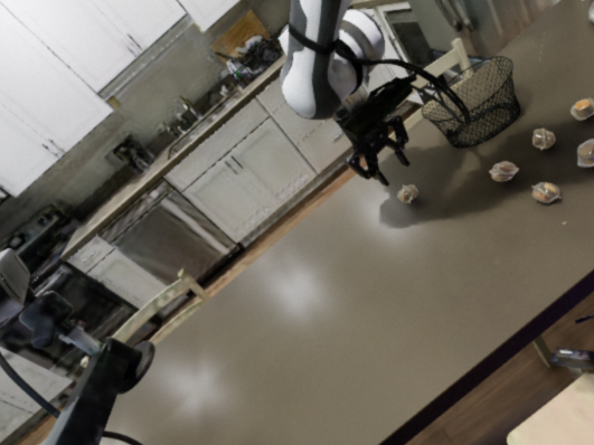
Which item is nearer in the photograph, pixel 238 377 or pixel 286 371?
pixel 286 371

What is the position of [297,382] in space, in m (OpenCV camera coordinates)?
(0.001, 0.290, 0.698)

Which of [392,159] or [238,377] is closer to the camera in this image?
[238,377]

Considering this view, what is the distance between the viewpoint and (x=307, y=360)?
71.9cm

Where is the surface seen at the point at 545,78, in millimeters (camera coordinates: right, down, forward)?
(552, -319, 833)

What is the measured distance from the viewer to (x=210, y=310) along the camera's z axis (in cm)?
106.8

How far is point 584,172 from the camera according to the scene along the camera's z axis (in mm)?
609

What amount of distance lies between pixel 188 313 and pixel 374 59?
3.444 feet

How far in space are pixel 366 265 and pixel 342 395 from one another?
0.266m

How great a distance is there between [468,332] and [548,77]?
0.633m

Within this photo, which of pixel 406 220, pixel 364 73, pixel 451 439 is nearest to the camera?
pixel 364 73

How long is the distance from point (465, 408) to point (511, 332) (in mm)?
1032

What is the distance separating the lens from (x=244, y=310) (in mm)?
965

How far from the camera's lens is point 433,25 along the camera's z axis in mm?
1710

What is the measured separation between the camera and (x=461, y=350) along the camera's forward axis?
21.33 inches

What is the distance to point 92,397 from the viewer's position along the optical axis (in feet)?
0.889

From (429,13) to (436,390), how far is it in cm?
167.1

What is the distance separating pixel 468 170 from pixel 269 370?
575mm

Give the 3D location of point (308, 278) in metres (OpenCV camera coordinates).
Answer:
(0.027, 0.129, 0.887)

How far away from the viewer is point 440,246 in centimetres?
69.9

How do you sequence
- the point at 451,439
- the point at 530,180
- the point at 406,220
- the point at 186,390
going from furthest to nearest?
the point at 451,439
the point at 186,390
the point at 406,220
the point at 530,180

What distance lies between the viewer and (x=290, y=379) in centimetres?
71.4

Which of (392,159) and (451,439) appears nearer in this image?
(392,159)
